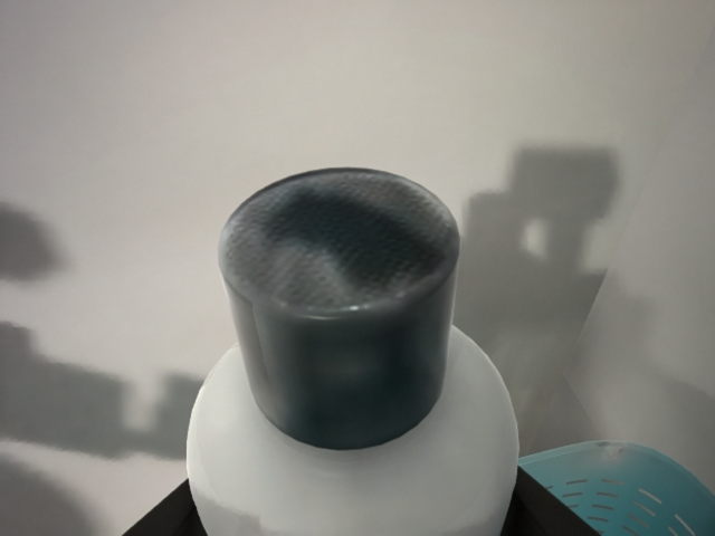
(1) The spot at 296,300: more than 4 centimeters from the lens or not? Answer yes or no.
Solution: yes
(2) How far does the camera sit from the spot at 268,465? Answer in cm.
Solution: 7.6 centimeters
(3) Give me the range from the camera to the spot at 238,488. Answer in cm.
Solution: 7.6 centimeters
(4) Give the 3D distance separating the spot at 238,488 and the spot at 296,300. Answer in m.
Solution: 0.033 meters
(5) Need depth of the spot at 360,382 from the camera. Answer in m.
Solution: 0.062 meters
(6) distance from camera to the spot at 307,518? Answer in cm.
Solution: 7.3 centimeters
